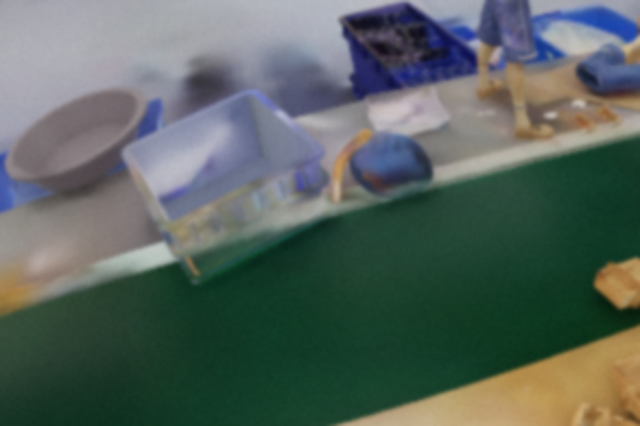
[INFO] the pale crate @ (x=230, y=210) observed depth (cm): 84.7
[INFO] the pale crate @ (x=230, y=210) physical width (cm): 26.8
